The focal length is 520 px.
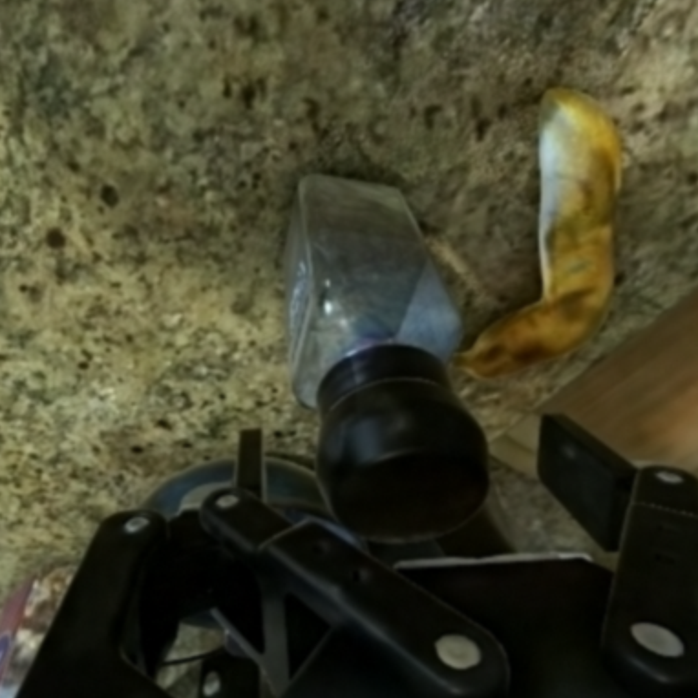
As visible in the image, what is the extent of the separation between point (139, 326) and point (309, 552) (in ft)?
0.85

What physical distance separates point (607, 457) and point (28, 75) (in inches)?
10.45

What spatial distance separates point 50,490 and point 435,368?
14.58 inches

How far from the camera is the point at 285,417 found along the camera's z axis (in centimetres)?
37.8

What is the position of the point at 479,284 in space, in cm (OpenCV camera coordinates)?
(7.6, -4.0, 32.3)

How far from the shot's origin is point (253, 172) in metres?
0.26

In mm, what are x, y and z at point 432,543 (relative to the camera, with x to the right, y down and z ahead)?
(74, 183, 507)

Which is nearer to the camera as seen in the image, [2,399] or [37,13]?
[37,13]

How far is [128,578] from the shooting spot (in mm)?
85

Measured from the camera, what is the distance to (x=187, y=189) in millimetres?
259

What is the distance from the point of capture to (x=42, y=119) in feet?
0.74

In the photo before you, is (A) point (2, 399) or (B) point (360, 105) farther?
(A) point (2, 399)

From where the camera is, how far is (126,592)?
0.08m

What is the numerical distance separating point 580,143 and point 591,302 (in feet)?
0.29

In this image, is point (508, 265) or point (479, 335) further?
point (479, 335)

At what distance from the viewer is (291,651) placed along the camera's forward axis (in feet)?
0.30

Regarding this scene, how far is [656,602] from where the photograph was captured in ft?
0.26
